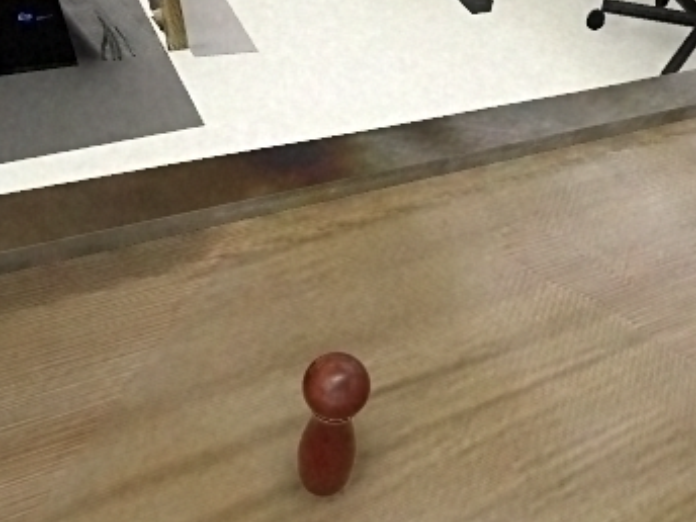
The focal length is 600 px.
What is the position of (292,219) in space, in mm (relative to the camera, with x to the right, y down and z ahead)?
(-24, -18, 280)

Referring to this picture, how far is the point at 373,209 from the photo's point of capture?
28.9 centimetres

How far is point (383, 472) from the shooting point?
20.5 cm

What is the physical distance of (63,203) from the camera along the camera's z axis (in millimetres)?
274

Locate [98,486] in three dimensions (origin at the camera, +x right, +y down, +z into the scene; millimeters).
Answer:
(-80, 74, 196)

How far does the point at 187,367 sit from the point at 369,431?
0.07 metres

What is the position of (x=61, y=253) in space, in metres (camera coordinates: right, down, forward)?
(-0.119, -0.001, 0.267)

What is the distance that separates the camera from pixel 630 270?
27.8 centimetres

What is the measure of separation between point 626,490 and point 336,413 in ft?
0.42

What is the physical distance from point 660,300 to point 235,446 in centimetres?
20.0

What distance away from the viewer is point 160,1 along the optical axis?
1.51 meters

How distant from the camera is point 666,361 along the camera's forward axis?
0.24 meters

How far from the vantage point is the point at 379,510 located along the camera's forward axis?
0.643ft

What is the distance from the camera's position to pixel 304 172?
301 mm

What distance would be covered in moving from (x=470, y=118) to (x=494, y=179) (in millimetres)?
49

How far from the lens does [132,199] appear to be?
0.916 ft

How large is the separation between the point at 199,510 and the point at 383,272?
122 millimetres
